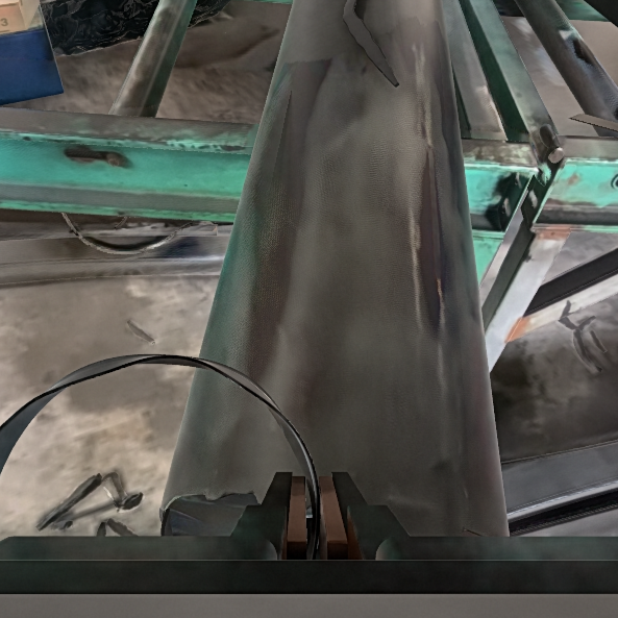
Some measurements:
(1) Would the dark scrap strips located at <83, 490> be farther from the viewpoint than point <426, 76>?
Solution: yep
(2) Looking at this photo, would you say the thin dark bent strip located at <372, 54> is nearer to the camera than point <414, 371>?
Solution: nope
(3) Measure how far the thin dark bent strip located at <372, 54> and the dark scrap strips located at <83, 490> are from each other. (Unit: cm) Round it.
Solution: 97
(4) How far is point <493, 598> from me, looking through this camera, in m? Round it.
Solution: 0.03
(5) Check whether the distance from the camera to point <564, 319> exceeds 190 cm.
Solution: nope
